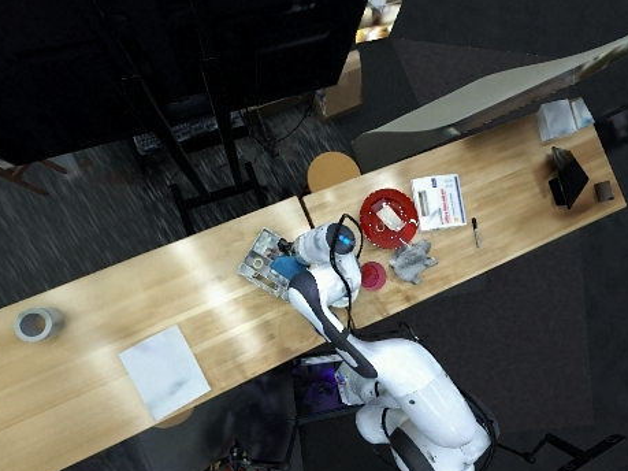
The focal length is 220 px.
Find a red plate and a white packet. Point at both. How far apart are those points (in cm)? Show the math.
Red plate: at (408, 207), depth ≈ 93.0 cm
White packet: at (386, 210), depth ≈ 92.4 cm
Offset across the image ≈ 9.7 cm
Depth offset = 93.0 - 92.4 = 0.6 cm
Distance = √(offset across the image² + depth offset²) = √(9.7² + 0.6²) = 9.7 cm
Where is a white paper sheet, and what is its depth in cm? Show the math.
Pixel: (158, 381)
Edges: (147, 338), (183, 406)
Apparent size = √((183 - 147)² + (406 - 338)²) = 77 px
Physical size ≈ 28.3 cm
Depth = focal length × physical size / apparent size = 220 × 28.3 / 77 = 80.9 cm
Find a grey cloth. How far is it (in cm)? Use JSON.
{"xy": [408, 259], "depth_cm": 89.5}
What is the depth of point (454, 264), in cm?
96.2
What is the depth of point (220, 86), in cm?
80.8
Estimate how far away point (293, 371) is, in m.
0.99
